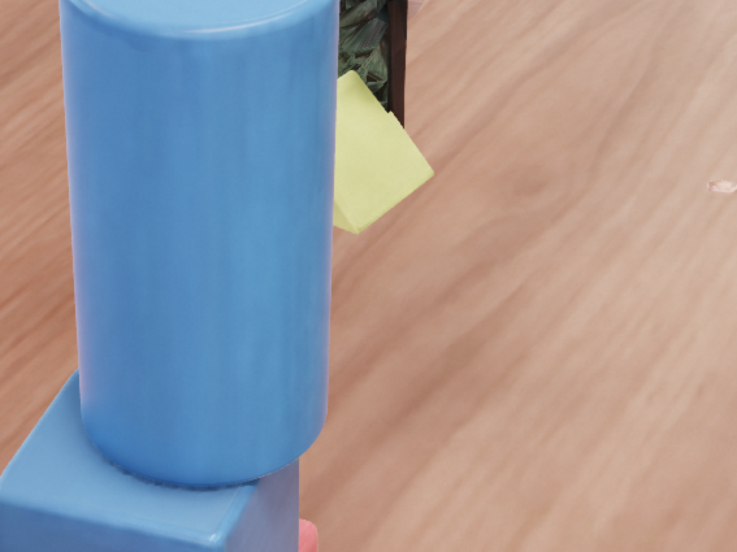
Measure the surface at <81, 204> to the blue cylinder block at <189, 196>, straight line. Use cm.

1.6

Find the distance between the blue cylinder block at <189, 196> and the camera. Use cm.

22.2

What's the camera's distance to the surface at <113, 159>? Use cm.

22.3

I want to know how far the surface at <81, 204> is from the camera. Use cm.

23.1

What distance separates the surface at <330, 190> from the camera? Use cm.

23.5

